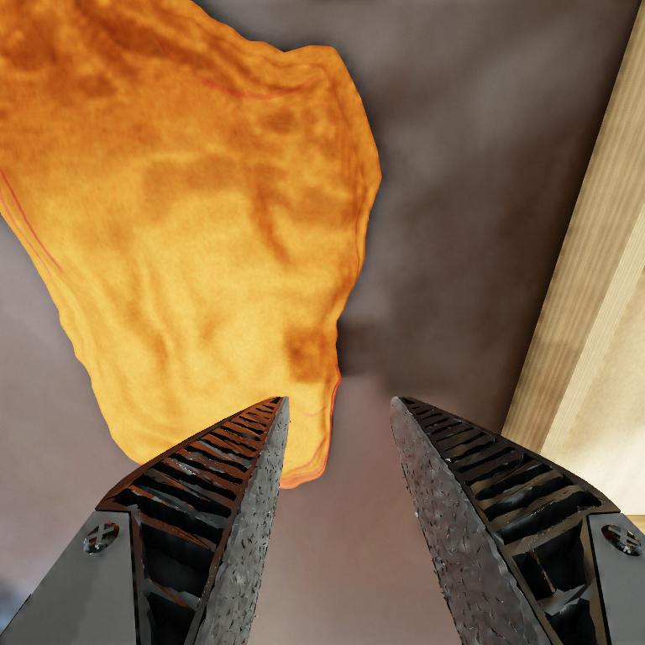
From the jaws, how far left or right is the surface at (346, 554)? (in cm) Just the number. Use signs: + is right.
+1.1
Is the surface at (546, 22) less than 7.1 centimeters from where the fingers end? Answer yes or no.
No
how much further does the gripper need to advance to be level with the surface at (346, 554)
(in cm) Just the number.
5.1
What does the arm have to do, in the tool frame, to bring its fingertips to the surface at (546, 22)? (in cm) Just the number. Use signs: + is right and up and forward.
+6.0, +11.5, +2.5
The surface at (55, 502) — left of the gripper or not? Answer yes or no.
Yes
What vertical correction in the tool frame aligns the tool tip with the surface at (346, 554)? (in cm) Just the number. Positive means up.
-16.1
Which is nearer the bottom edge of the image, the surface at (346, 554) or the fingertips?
The surface at (346, 554)
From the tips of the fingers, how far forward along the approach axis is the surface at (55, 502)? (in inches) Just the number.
2.0
